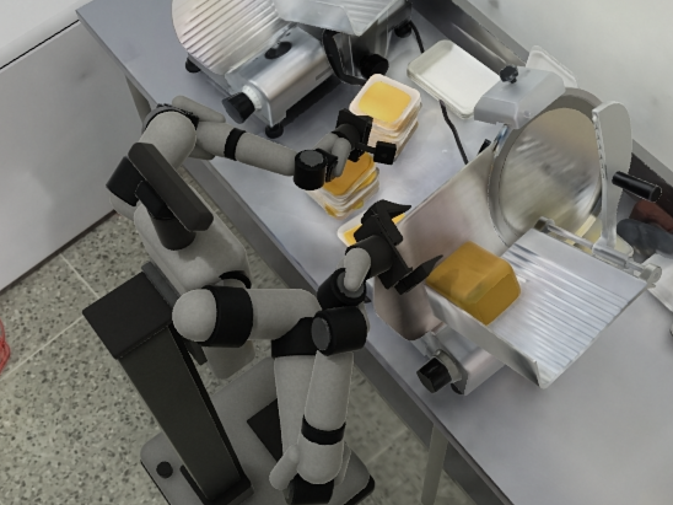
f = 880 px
Q1. Estimate the distance between the camera and the yellow cheese block at (466, 273).
A1. It's 1.53m away.

Q2. Which is further into the scene, the large foam tray at (447, 66) or the grey cloth at (657, 238)?
A2. The large foam tray, it's more distant.

Q3. In terms of distance to the camera, which is greater: the cheese tray at (380, 105) or the silver deli slicer at (547, 338)?
A3. The more distant is the cheese tray.

Q4. Which one's nearer, the point at (415, 434) or the point at (224, 155)?
A4. The point at (224, 155), it seems.

Q5. The point at (489, 152) is how far from the camera?
A5. I'd say 1.55m.

Q6. What's the distance from my viewpoint to the point at (403, 251)?
A6. 1.52m.

